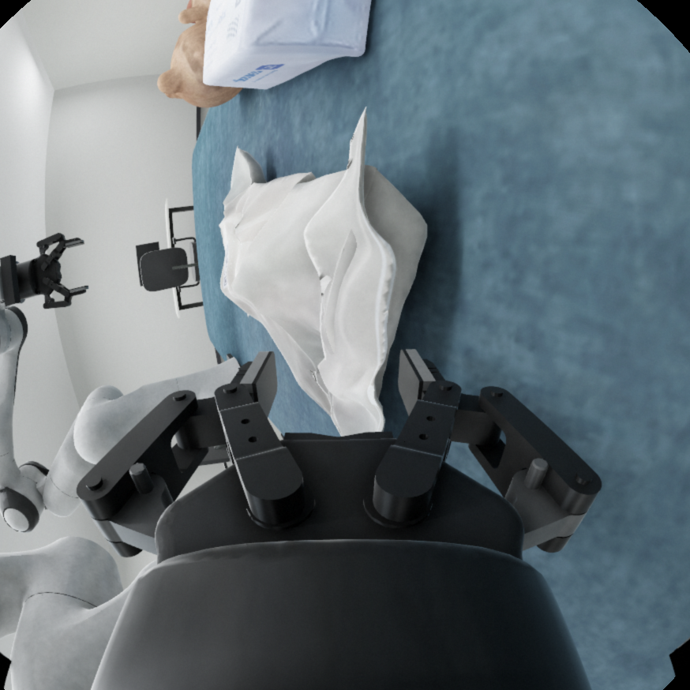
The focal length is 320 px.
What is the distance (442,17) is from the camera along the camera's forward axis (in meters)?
0.109

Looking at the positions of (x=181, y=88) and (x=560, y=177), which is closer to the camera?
(x=560, y=177)

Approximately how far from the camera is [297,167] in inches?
11.26

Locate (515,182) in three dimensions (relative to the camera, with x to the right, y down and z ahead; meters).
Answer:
(0.076, -0.073, 0.118)

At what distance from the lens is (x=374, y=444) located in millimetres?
84

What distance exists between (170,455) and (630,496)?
18.1 centimetres

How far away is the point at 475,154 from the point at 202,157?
878 millimetres

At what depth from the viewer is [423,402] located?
9.3 centimetres

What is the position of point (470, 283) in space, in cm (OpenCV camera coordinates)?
(6.4, -3.2, 15.5)

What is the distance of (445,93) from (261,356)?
0.168 meters

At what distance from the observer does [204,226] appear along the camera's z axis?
0.823 meters

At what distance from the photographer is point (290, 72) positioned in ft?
0.750

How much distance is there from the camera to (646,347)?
0.083 metres

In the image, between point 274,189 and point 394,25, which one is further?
point 274,189

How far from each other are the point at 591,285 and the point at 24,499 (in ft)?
2.995

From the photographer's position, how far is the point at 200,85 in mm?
298

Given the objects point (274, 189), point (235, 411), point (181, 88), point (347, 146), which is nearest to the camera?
point (235, 411)

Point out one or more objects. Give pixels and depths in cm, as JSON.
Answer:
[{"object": "off-white bag", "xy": [360, 265], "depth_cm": 15.4}]
